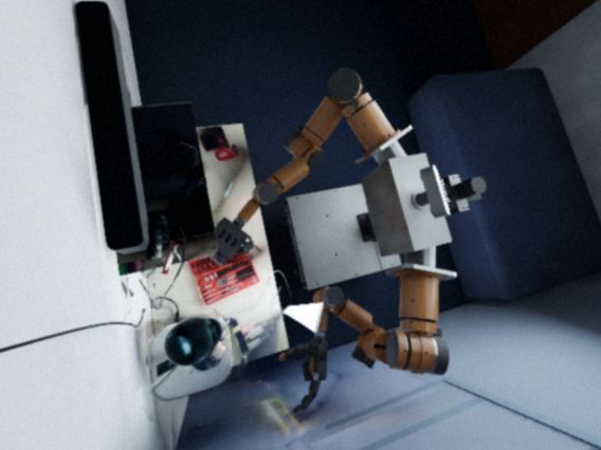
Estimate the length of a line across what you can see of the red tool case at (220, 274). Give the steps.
Actual span ≈ 24.5 cm
Opposite edges: (195, 284), (252, 263)
Span in the image = √((252 - 195)² + (284 - 263)²) = 61 px
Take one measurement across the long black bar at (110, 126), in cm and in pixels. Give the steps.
Actual span ≈ 12.9 cm
Opposite edges: (91, 129), (133, 123)
Span in the image = √((133 - 91)² + (129 - 123)²) = 42 px
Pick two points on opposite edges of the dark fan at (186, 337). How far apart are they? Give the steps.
Actual span ≈ 13.9 cm
Opposite edges: (184, 319), (190, 365)
Span in the image = √((190 - 184)² + (365 - 319)²) = 46 px
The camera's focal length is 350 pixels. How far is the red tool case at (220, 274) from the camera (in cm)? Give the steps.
Distance = focal length × actual span / span in the image = 350 × 24.5 / 61 = 140.6 cm
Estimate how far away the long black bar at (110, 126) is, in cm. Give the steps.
Distance = focal length × actual span / span in the image = 350 × 12.9 / 42 = 107.5 cm
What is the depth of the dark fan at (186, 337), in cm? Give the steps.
Distance = focal length × actual span / span in the image = 350 × 13.9 / 46 = 105.8 cm
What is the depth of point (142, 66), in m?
2.381
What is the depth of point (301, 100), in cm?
265.0
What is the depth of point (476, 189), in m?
1.204
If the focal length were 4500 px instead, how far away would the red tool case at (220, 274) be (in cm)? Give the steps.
Distance = focal length × actual span / span in the image = 4500 × 24.5 / 61 = 1807.4 cm
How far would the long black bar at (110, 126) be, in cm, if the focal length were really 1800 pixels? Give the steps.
Distance = focal length × actual span / span in the image = 1800 × 12.9 / 42 = 552.9 cm
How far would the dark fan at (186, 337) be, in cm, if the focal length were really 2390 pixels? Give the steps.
Distance = focal length × actual span / span in the image = 2390 × 13.9 / 46 = 722.2 cm
